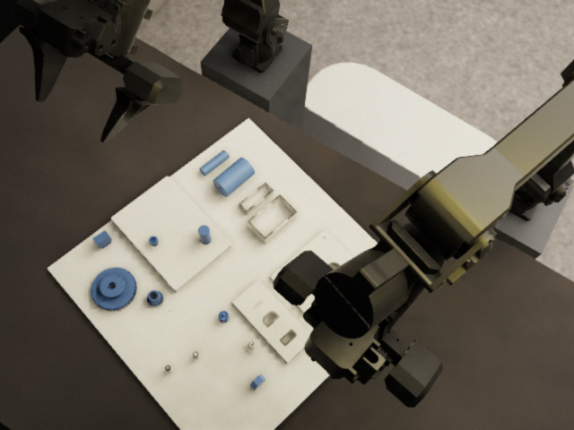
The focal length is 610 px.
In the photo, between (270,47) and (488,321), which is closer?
(488,321)

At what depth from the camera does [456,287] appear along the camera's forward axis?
902 mm

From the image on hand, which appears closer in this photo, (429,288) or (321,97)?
(429,288)

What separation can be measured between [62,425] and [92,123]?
0.459 meters

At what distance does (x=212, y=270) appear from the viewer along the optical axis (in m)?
0.889

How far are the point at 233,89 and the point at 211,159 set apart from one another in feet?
0.568

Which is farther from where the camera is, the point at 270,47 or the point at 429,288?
the point at 270,47

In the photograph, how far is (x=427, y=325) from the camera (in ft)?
2.877

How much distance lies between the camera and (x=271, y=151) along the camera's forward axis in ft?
3.188

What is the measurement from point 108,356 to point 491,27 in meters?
1.779

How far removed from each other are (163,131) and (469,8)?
1.523 m

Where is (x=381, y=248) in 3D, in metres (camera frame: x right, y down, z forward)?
(0.080, 0.029, 0.514)

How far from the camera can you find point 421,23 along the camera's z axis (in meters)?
2.077

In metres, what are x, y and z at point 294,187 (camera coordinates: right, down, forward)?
(0.012, -0.043, 0.948)

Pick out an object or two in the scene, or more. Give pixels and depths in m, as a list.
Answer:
- large blue cylinder [242,174]: 0.921 m
- thin blue cylinder [214,164]: 0.943 m

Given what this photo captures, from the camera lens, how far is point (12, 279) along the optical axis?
0.878m

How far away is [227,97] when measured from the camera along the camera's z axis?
1016mm

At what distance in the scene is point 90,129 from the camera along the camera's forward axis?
980 mm
